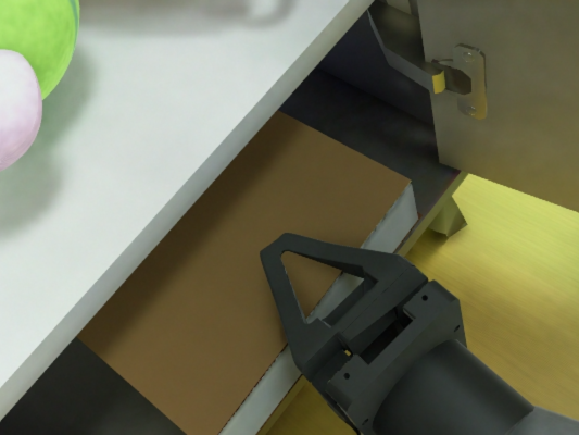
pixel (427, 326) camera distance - 11 inches
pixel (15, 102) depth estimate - 10 inches
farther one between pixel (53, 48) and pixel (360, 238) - Pixel (360, 238)
